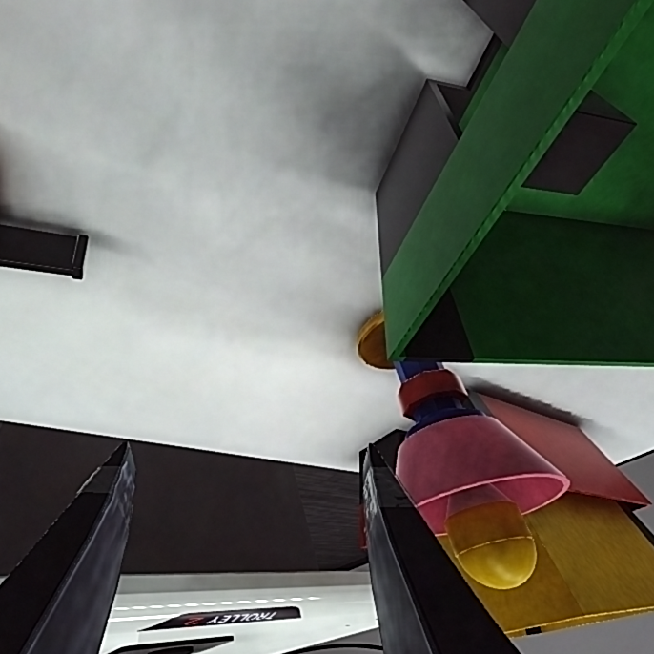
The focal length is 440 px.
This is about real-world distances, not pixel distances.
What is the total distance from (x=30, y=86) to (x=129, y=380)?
14.5cm

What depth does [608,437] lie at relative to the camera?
0.438m

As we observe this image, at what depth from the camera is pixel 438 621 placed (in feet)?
0.246

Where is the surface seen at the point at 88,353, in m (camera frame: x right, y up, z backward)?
(-0.114, -0.013, -0.199)

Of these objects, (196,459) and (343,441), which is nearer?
(343,441)

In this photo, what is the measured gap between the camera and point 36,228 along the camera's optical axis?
0.475 feet

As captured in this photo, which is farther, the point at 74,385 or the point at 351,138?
the point at 74,385

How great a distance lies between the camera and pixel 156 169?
14.0cm

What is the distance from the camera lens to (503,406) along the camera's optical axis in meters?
0.324

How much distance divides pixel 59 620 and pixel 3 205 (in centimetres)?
12.7

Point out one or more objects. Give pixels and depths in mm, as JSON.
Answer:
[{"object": "yellow light bulb", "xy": [472, 532], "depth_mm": 166}]

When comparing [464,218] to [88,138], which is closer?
[464,218]

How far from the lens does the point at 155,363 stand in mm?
216

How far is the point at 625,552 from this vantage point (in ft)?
0.962

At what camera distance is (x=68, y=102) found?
0.390 feet

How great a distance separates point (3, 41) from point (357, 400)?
9.51 inches

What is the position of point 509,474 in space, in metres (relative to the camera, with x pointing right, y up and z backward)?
(0.060, -0.050, -0.157)

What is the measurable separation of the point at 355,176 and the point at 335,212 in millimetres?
15
